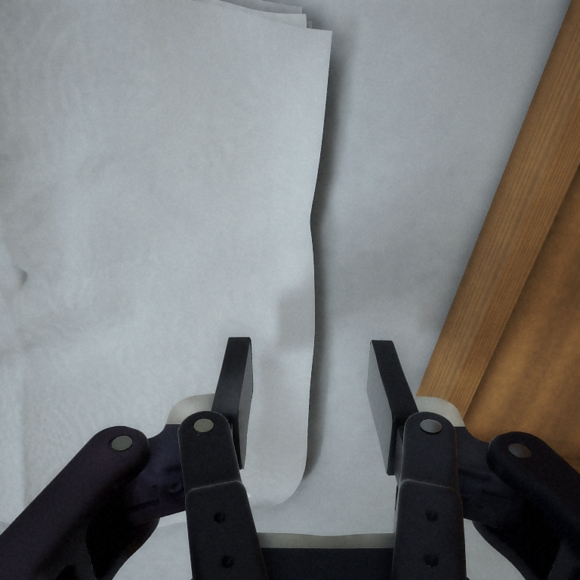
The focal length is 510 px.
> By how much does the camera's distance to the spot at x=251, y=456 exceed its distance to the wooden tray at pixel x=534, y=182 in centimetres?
6.6cm
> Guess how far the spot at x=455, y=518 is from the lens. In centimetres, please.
9.4cm
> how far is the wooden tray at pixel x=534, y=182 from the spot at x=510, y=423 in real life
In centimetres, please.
10.2cm
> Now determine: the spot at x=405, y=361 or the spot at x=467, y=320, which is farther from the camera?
the spot at x=405, y=361
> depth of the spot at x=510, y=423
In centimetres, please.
20.2cm
